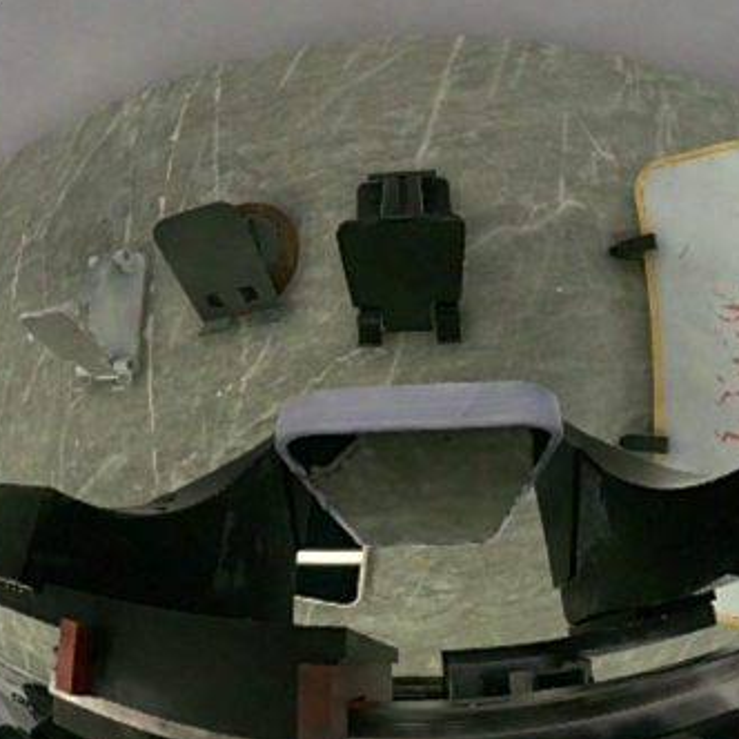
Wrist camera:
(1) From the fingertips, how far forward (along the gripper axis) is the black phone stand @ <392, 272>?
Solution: Estimated 11.7 cm.
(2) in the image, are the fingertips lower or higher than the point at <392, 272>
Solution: The fingertips are lower in the image.
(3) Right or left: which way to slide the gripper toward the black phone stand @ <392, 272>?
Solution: That's left.
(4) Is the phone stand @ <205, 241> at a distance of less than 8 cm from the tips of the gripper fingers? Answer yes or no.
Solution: no
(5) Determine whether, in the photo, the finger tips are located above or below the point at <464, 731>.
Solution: The finger tips appear above the point at <464, 731> in the photo.
